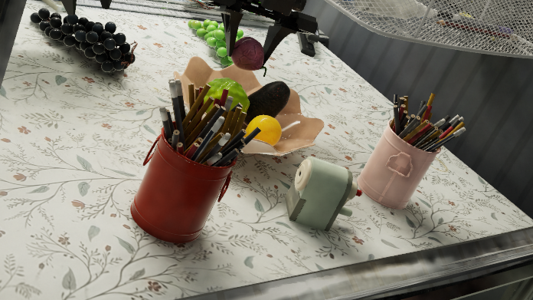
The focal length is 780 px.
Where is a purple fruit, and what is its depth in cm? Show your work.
Pixel: (250, 54)
Opposite edges: (246, 70), (256, 39)
Span in pixels = sqrt((256 - 246)^2 + (70 - 39)^2) = 33 px
True span: about 5.2 cm
Distance from the camera = focal length * true span / span in pixels = 780 * 5.2 / 33 = 122.9 cm
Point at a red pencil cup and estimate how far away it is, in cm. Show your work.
Pixel: (169, 178)
Opposite edges: (144, 175), (214, 204)
Span in pixels = sqrt((214 - 144)^2 + (204 - 175)^2) = 76 px
True span: about 9.0 cm
Distance from the camera = focal length * true span / span in pixels = 780 * 9.0 / 76 = 92.4 cm
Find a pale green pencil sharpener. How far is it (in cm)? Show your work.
Pixel: (314, 184)
Opposite edges: (312, 227), (333, 164)
Span in pixels = sqrt((333 - 312)^2 + (227 - 164)^2) = 66 px
True span: about 9.6 cm
Distance from the camera = focal length * true span / span in pixels = 780 * 9.6 / 66 = 113.5 cm
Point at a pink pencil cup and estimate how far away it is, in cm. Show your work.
Pixel: (379, 175)
Opposite edges: (372, 153), (420, 181)
Span in pixels = sqrt((420 - 372)^2 + (181 - 153)^2) = 56 px
True span: about 8.9 cm
Distance from the camera = focal length * true span / span in pixels = 780 * 8.9 / 56 = 124.0 cm
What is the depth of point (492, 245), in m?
1.34
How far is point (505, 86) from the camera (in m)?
1.59
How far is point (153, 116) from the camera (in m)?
1.19
